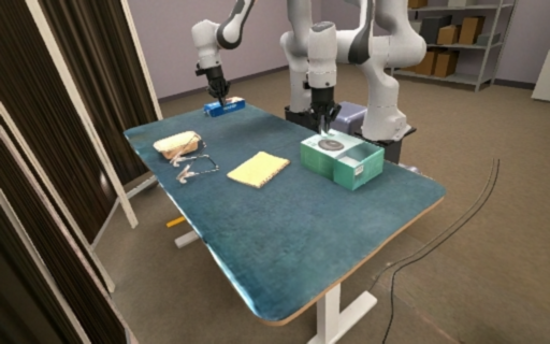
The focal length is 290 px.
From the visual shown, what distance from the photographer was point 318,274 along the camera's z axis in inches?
26.48

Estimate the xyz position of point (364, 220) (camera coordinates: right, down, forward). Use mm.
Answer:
(250, 136, 812)

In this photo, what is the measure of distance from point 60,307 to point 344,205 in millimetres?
697

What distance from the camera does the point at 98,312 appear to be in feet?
2.77

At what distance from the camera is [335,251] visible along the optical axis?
2.390 feet

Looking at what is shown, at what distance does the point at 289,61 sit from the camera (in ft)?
4.83

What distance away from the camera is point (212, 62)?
4.003 feet

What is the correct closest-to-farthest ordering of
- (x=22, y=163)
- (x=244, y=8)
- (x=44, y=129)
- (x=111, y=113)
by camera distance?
1. (x=22, y=163)
2. (x=244, y=8)
3. (x=44, y=129)
4. (x=111, y=113)

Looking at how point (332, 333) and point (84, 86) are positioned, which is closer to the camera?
point (332, 333)

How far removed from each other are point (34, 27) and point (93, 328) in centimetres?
138.4

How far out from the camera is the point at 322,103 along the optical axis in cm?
97.3

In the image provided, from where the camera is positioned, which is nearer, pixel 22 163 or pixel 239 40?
pixel 22 163

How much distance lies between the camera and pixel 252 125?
1481 millimetres

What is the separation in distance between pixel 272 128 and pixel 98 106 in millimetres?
1059

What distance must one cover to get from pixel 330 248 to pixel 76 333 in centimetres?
54.2

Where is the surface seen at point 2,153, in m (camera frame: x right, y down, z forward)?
(-0.589, -0.041, 0.628)

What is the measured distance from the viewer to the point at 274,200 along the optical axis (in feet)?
3.04
